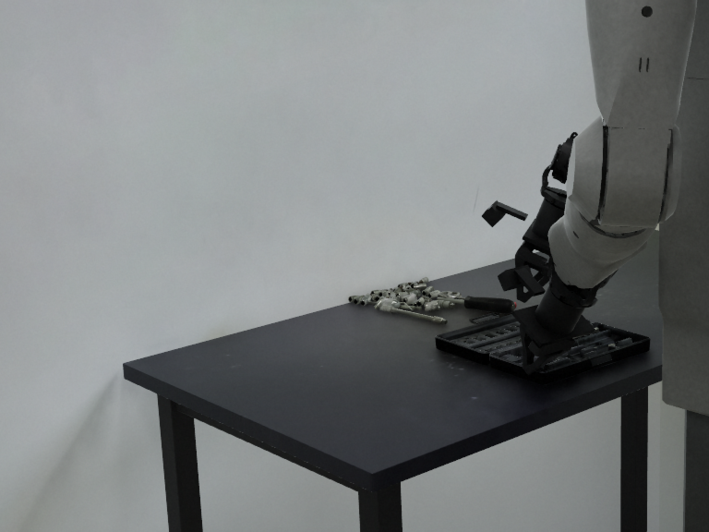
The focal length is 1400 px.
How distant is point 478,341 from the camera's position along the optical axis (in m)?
2.14

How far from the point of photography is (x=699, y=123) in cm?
164.3

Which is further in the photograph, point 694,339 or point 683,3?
point 694,339

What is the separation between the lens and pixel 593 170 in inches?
54.82

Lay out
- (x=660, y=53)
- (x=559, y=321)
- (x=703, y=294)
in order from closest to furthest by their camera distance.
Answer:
(x=660, y=53) < (x=703, y=294) < (x=559, y=321)

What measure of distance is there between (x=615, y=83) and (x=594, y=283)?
41.2 cm

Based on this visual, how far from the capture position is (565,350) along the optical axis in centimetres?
193.8

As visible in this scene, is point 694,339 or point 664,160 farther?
point 694,339

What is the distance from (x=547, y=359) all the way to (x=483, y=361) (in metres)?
0.16

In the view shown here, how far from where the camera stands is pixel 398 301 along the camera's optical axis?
7.770 ft

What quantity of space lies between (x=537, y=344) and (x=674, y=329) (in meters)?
0.21

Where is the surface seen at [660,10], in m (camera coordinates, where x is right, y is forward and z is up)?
(0.296, 1.358, 0.247)

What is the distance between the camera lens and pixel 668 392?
1.77 m

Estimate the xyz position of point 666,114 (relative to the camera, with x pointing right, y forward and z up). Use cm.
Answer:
(30.3, 136.6, 14.8)

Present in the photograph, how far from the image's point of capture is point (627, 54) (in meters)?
1.36

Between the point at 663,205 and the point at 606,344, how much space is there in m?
0.70

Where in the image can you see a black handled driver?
(480, 302)

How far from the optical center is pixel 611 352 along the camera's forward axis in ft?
6.71
